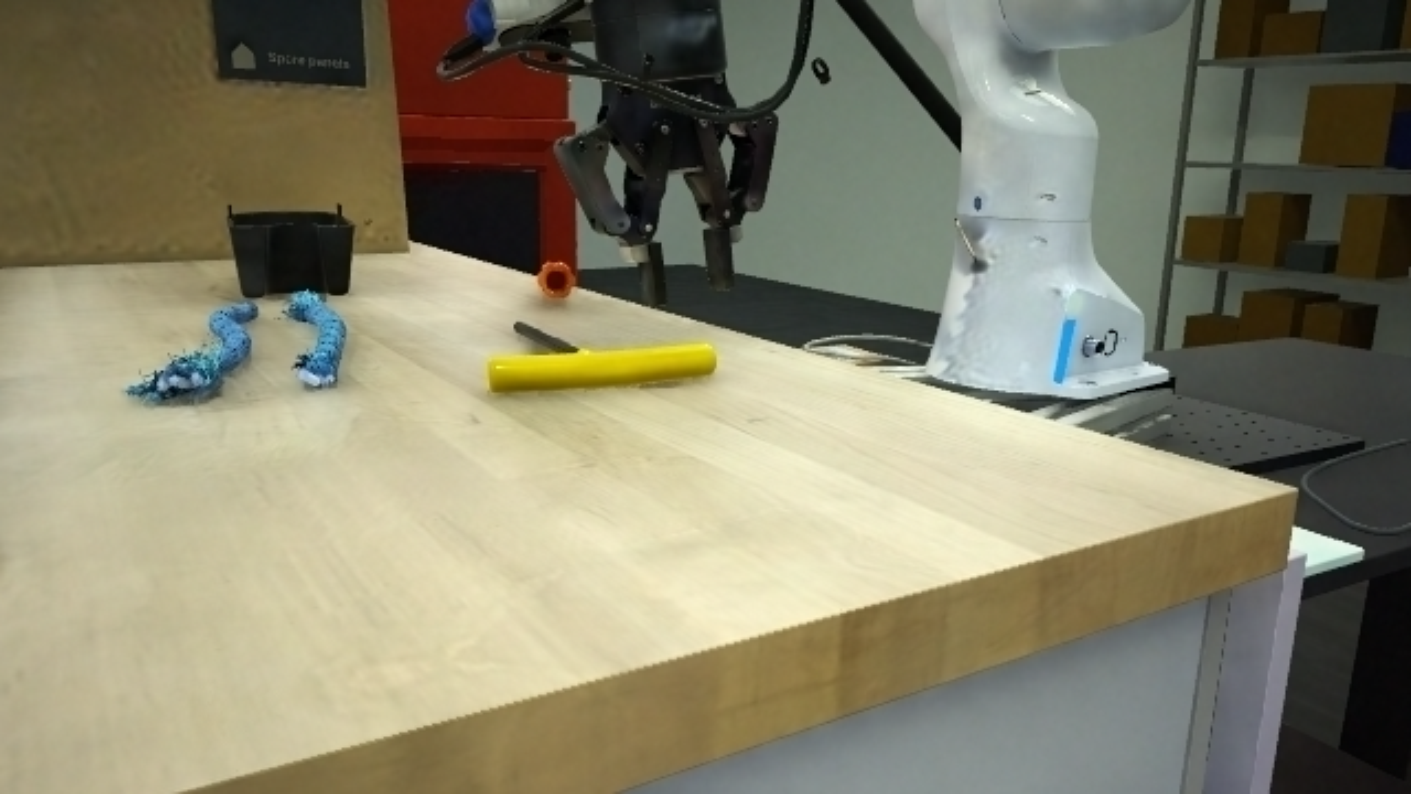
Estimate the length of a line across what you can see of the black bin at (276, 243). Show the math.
Actual size ≈ 9.0 cm
Edges: (234, 251), (352, 249)
Size in the image = √((352 − 234)² + (251 − 249)²) = 118 px
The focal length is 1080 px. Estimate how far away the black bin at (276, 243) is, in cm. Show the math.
Distance from the camera = focal length × actual size / size in the image = 1080 × 9.0 / 118 = 82.4 cm
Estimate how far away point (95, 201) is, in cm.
106.1
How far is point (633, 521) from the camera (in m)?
0.381
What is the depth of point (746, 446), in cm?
47.8
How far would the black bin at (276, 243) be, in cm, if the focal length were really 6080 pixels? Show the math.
Distance from the camera = focal length × actual size / size in the image = 6080 × 9.0 / 118 = 463.7 cm
